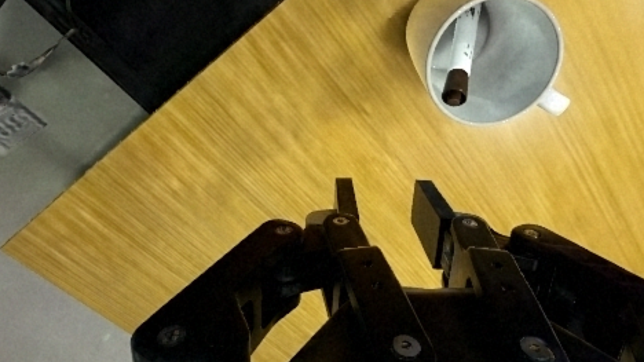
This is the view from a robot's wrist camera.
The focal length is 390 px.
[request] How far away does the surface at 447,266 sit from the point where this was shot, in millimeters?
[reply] Its depth is about 136 mm.
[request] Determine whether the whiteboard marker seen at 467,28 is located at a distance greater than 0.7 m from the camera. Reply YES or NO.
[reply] NO
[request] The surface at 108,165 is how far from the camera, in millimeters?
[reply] Approximately 447 mm.
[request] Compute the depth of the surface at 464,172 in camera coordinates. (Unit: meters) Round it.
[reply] Close to 0.44 m.
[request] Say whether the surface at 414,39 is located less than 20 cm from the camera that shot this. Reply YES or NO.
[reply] NO
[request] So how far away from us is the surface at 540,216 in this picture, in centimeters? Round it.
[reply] Around 47 cm.
